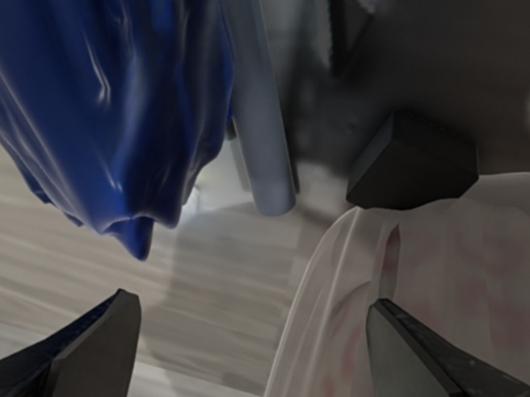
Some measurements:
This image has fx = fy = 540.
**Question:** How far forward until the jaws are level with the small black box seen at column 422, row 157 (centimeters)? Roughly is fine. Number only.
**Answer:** 10

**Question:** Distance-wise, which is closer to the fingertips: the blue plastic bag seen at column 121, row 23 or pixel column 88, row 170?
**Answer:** pixel column 88, row 170

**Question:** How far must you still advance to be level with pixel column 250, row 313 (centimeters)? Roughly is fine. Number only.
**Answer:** 15

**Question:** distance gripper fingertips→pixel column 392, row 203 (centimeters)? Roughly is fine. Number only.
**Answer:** 15

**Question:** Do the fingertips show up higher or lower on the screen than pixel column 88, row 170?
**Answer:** lower

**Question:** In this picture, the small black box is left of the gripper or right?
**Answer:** right

